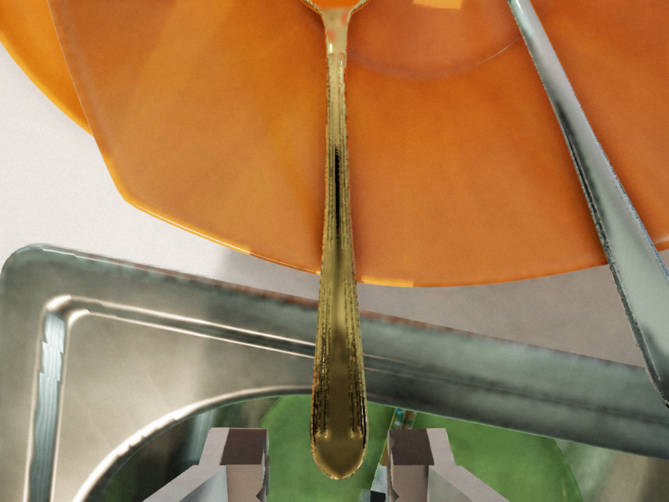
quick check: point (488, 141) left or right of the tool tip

Right.

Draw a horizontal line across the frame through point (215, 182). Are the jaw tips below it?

Yes.

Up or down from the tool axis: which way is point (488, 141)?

Up.

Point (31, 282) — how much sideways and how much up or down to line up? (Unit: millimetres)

111 mm left and 13 mm up.

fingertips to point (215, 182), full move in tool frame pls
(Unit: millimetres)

30 mm left, 64 mm up and 28 mm forward.

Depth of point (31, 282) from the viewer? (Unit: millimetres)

~247 mm.

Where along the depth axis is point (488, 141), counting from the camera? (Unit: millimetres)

~199 mm.

